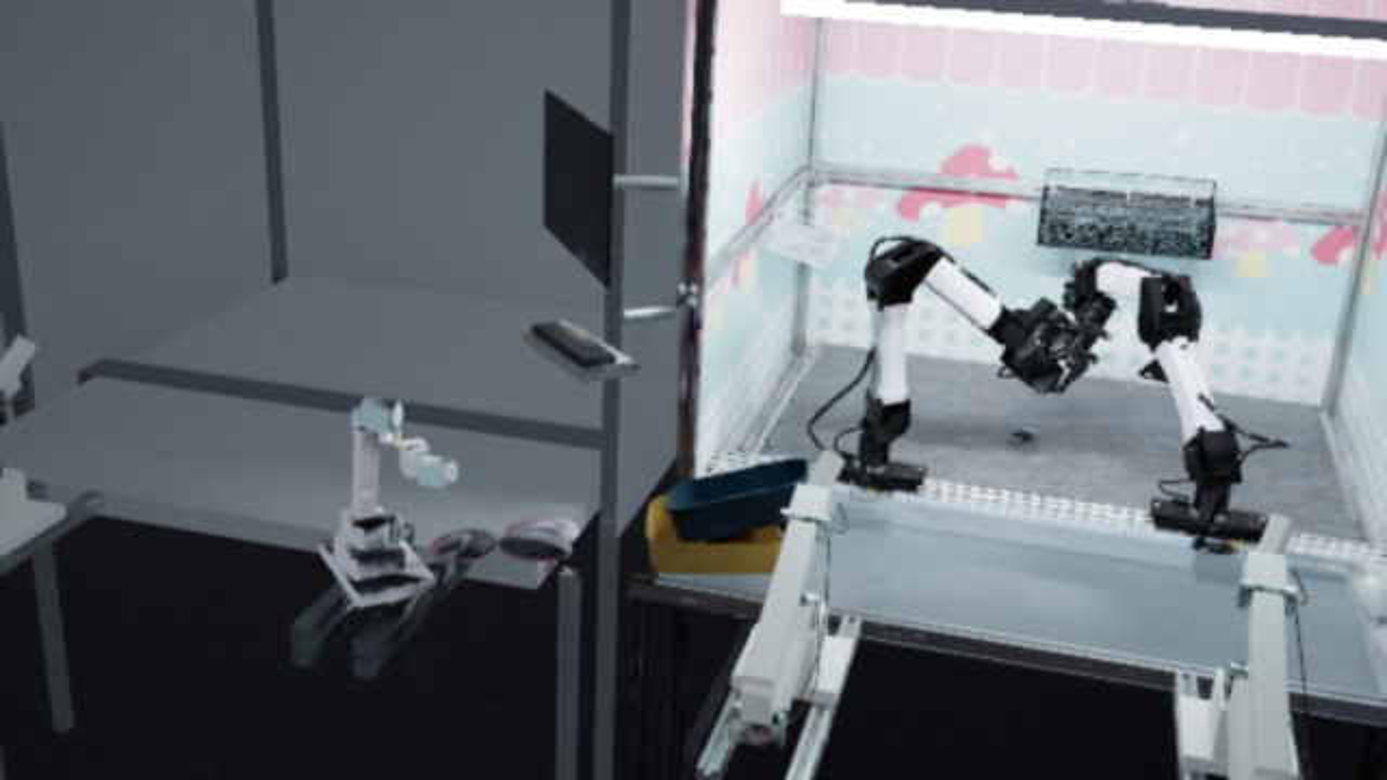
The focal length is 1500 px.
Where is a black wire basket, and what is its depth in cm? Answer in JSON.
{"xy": [1067, 237], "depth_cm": 325.9}
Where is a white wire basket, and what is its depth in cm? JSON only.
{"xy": [781, 217], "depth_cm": 308.5}
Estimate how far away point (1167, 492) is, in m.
2.705
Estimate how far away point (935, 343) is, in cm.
353.5
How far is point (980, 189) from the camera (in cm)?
334.9
